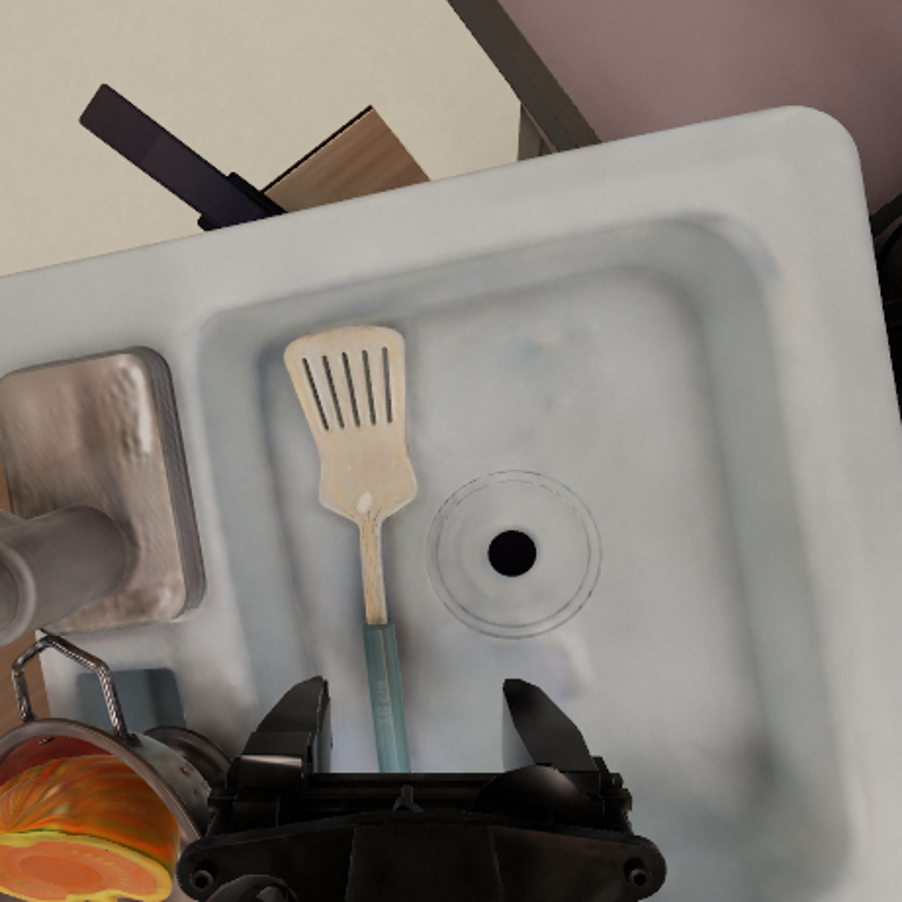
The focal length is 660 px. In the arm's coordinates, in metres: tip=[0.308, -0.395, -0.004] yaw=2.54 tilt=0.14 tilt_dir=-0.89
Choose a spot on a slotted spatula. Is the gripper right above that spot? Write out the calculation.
Slotted spatula: pixel (347, 458)
Going straight down, the gripper lands at: (435, 649)
Error right in the image ~ -0.033 m
Error up in the image ~ 0.075 m
Image right, in the arm's axes = (cos(yaw), sin(yaw)) = (cos(2.54), sin(2.54)) = (-0.824, 0.566)
Image up, in the arm's axes = (-sin(yaw), cos(yaw)) = (-0.566, -0.824)
Move = error right * image right + error up * image up = -0.033 * (-0.824, 0.566) + 0.075 * (-0.566, -0.824) = (-0.015, -0.080) m
Goal = tip + move = (0.308, -0.395) + (-0.015, -0.080) = (0.293, -0.475) m
Length of the move = sqrt((-0.015)**2 + (-0.080)**2) = 0.081 m
Lined up (within 0.02 m)? 0.081 >= 0.02, so no
